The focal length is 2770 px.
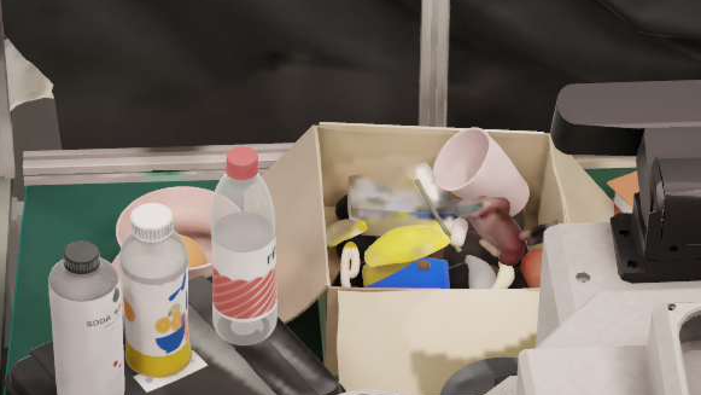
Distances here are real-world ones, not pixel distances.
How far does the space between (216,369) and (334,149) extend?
405 mm

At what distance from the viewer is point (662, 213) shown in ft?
5.856

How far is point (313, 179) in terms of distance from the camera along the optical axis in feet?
9.619

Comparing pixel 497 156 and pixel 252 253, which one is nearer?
pixel 252 253

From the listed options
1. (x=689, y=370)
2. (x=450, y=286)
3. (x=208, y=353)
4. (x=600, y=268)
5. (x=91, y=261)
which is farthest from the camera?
(x=450, y=286)

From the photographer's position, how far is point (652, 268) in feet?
5.947

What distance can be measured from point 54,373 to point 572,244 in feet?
3.125

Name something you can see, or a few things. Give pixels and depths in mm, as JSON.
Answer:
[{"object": "dark red toy", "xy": [488, 221], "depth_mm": 2923}, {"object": "white bottle", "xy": [92, 336], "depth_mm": 2569}, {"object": "clear plastic bottle", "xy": [250, 201], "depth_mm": 2605}]

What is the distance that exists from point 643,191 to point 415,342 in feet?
3.168

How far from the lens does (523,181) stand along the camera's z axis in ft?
9.800

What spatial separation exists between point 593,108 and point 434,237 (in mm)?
1085

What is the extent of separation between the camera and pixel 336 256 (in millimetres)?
3002

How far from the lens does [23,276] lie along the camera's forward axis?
2.979 m

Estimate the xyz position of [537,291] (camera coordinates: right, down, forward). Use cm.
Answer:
(18.8, 9.5, 279.3)

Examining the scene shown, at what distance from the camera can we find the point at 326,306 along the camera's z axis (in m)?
2.812

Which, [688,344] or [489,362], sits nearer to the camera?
[688,344]

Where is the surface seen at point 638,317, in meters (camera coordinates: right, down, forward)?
(0.175, 0.072, 1.679)

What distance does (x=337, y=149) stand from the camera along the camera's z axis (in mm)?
3017
